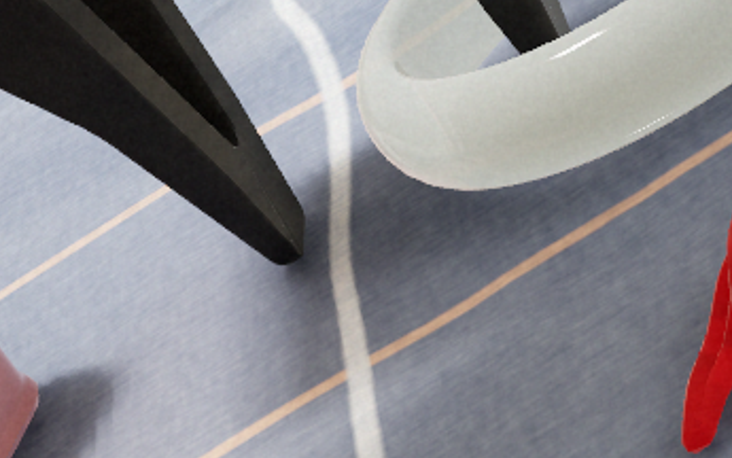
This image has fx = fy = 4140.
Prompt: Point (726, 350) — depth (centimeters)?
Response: 40.0cm

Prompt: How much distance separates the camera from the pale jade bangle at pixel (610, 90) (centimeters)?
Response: 46.2cm

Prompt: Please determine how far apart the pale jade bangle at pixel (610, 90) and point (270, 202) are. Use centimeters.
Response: 5.7cm

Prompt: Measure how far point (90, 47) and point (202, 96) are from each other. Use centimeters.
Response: 3.4cm

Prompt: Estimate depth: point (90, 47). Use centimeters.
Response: 47.4cm

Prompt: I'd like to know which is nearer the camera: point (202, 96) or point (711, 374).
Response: point (711, 374)

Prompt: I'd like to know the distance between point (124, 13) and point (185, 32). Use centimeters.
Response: 0.9cm

